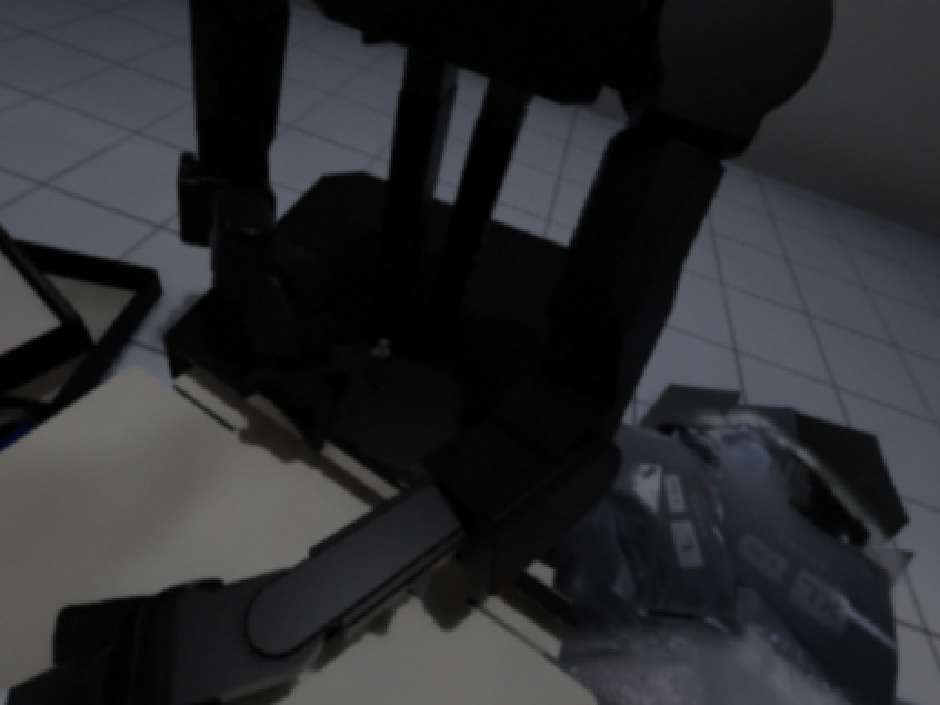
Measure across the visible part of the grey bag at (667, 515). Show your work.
True span ≈ 33.0 cm
Endpoints: (651, 429), (685, 613)
Apparent span = √((685 - 651)² + (613 - 429)²) = 187 px
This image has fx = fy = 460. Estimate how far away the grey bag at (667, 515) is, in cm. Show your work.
Depth = focal length × true span / apparent span = 460 × 33.0 / 187 = 81.2 cm
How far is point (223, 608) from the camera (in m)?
0.29
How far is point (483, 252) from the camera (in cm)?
93.2
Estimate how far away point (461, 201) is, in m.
0.60
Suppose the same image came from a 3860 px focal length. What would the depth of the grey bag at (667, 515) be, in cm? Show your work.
Depth = focal length × true span / apparent span = 3860 × 33.0 / 187 = 681.2 cm
